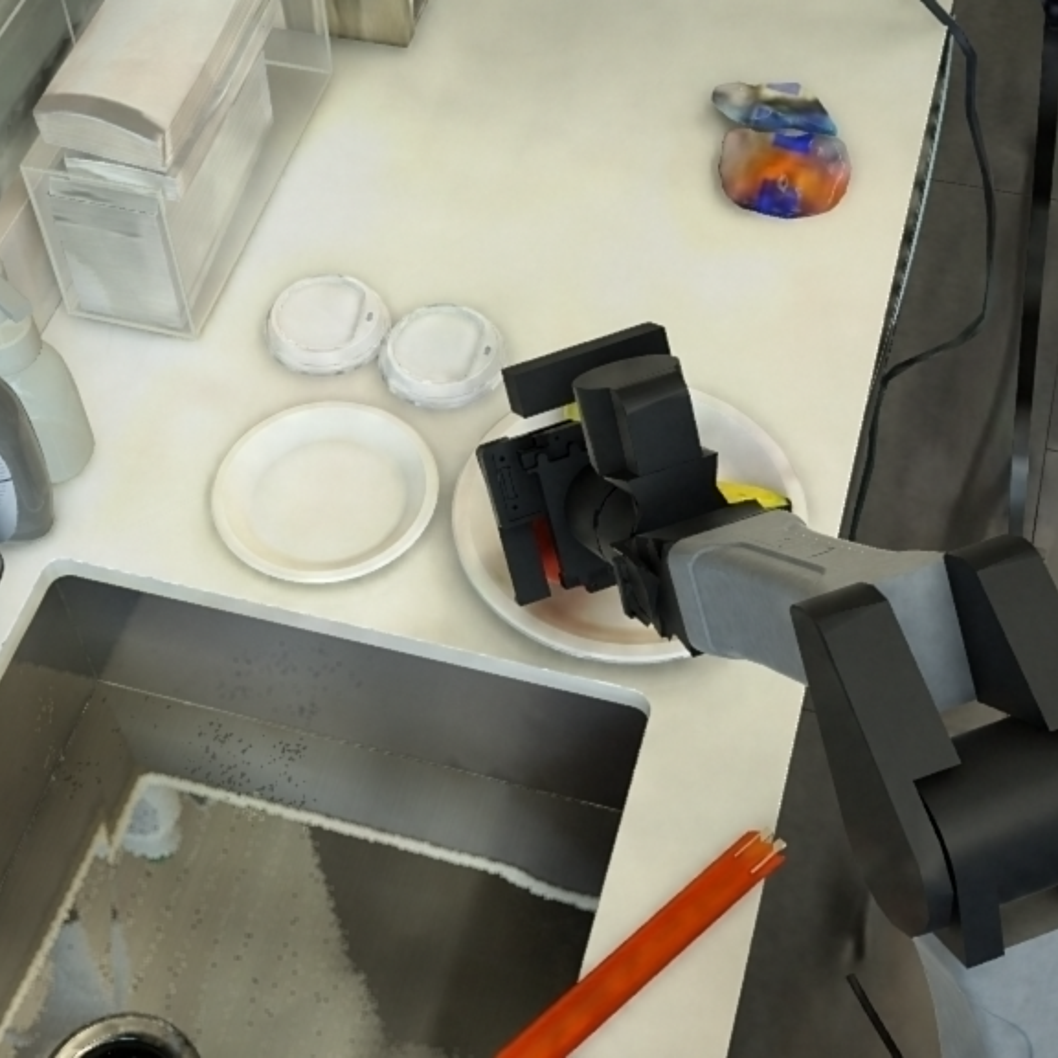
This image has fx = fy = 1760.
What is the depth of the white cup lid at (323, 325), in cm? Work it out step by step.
Actual span ≈ 9.1 cm
Edge pixels: (264, 325), (390, 325)
Apparent span = 390 - 264 = 126 px
Distance from the camera = focal length · actual span / apparent span = 1760 · 9.1 / 126 = 127.1 cm
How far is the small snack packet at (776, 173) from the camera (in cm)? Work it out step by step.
Actual span ≈ 9.9 cm
Edge pixels: (718, 170), (850, 178)
Apparent span = √((850 - 718)² + (178 - 170)²) = 132 px
Distance from the camera = focal length · actual span / apparent span = 1760 · 9.9 / 132 = 132.0 cm
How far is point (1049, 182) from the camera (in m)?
1.657
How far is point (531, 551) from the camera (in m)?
1.037
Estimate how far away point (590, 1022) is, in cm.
95.5
